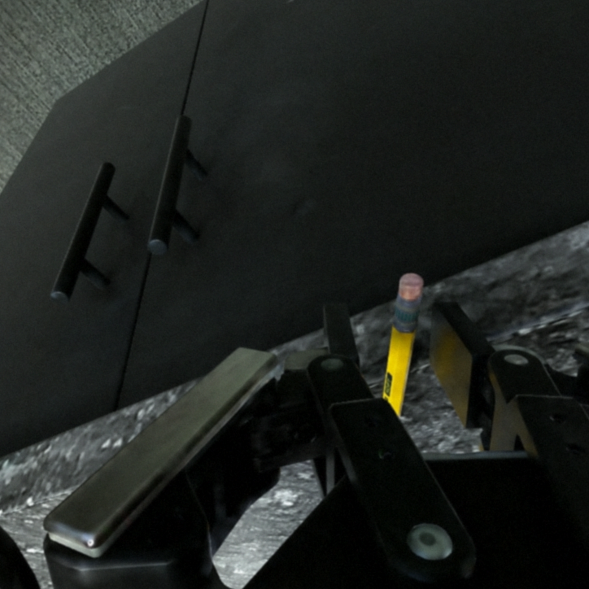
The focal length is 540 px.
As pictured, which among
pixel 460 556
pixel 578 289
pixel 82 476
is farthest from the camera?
pixel 82 476

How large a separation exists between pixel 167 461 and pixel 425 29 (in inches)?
14.91

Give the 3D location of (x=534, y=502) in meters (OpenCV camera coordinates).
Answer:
(0.038, 0.033, 0.086)

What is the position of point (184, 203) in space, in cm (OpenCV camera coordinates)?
(-8.2, -6.7, 40.5)

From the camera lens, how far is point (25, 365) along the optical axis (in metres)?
0.374

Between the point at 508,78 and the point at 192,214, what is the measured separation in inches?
8.59

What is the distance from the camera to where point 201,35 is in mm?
696

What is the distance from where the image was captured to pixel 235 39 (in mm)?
596

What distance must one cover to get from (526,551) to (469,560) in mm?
14

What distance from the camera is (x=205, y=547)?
7.9 cm

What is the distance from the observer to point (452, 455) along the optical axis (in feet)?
0.322

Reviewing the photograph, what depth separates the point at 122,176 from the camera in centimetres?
51.1

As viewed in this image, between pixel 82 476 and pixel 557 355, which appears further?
pixel 82 476

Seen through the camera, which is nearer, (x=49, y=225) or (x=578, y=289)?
(x=578, y=289)

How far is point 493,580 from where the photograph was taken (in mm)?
73

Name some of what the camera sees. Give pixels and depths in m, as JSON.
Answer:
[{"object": "yellow pencil", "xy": [413, 287], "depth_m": 0.156}]

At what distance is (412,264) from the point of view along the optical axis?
24.5 centimetres

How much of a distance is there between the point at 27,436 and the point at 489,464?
0.298 meters
